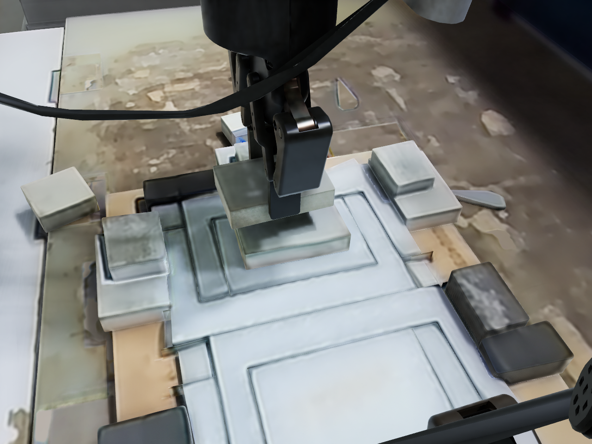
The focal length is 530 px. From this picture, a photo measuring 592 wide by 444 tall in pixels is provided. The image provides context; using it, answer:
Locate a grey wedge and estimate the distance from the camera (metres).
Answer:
(490, 197), 0.498 metres

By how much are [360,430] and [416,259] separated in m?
0.152

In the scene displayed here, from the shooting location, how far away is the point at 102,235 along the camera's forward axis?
1.350ft

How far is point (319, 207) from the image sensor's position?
38.3 centimetres

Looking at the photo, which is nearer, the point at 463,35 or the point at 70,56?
the point at 70,56

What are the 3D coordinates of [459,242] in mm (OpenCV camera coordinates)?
(136, 17, 440)

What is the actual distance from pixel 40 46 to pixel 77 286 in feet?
1.506

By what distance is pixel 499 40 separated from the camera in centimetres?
74.2

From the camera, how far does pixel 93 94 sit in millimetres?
621

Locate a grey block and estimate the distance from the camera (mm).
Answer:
(251, 181), 378 mm

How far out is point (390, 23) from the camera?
772mm

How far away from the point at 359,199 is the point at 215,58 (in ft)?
1.122

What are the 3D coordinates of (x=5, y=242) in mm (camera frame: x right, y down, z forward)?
(-256, 18, 467)

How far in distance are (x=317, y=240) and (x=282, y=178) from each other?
0.104 m

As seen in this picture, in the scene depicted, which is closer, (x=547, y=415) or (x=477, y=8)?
(x=547, y=415)

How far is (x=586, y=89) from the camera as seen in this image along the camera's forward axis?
0.652 m

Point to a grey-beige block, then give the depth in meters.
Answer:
(56, 197), 0.465 meters

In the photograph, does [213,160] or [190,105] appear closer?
[213,160]

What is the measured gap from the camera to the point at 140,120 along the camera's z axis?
58.4cm

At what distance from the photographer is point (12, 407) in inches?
14.12
